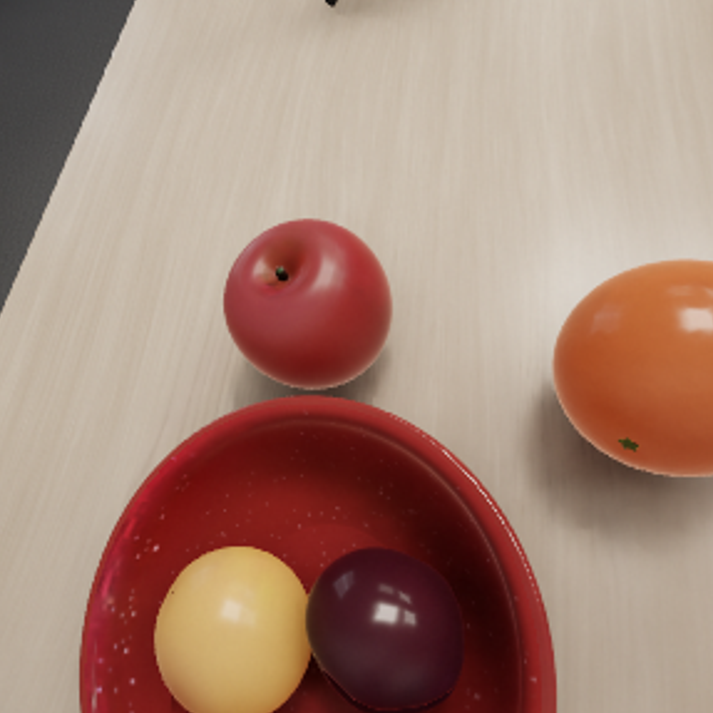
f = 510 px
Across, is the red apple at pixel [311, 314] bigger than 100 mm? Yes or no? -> No.
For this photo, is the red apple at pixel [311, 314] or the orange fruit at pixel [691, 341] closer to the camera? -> The orange fruit.
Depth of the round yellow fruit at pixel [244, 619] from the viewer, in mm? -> Roughly 172 mm.
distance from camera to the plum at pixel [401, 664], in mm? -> Roughly 153 mm.
